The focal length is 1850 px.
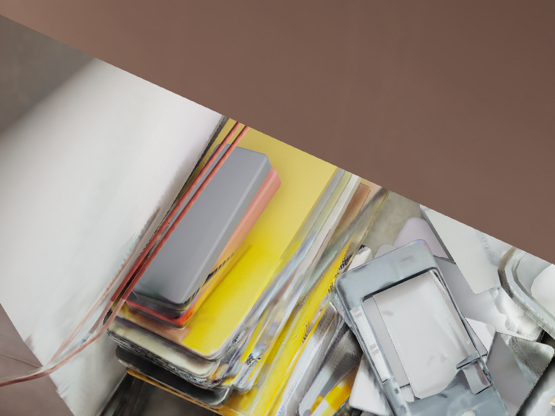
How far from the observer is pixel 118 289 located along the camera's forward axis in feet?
3.22

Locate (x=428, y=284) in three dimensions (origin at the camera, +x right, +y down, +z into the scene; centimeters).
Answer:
(9.0, 4.6, 111.1)

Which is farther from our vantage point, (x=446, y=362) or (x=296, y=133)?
(x=446, y=362)

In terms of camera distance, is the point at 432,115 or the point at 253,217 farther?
the point at 253,217

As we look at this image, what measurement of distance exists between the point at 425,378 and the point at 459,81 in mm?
561

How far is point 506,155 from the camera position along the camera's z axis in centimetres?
57.9

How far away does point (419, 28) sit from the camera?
529 millimetres

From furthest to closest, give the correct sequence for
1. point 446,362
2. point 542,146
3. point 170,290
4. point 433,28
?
1. point 446,362
2. point 170,290
3. point 542,146
4. point 433,28

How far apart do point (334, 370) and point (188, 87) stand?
1.563 feet

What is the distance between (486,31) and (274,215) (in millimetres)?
568

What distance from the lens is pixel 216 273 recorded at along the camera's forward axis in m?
1.05

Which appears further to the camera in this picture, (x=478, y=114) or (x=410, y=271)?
(x=410, y=271)

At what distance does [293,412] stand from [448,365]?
0.10m

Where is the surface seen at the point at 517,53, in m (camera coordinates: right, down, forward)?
(0.066, -0.043, 0.511)

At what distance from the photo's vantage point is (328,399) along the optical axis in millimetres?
1112

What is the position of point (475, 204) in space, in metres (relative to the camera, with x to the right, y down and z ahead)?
(0.068, -0.001, 0.631)

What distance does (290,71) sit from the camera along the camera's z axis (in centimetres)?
60.9

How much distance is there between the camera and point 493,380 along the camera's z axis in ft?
3.59

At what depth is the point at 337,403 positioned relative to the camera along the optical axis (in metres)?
1.11

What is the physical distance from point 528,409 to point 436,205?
47.7 centimetres

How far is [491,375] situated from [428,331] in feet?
0.15

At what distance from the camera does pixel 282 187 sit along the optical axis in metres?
1.08

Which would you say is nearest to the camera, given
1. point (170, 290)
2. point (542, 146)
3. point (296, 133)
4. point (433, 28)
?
point (433, 28)
